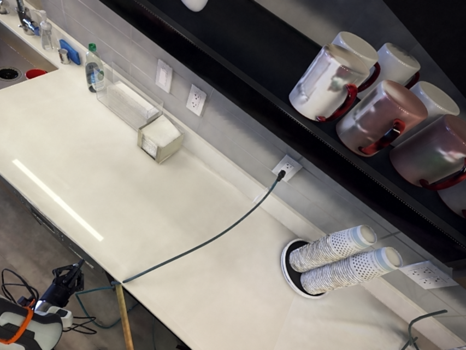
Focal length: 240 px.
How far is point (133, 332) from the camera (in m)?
1.391
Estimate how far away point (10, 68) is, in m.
1.271
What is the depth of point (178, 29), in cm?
42.7
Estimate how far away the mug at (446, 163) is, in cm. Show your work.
True size ≈ 9.5 cm
Opposite edges: (423, 129), (459, 183)
Size in pixels = sqrt((459 - 423)^2 + (183 - 129)^2) = 65 px
Distance = focal length * true size / size in pixels = 240 * 9.5 / 65 = 35.1 cm
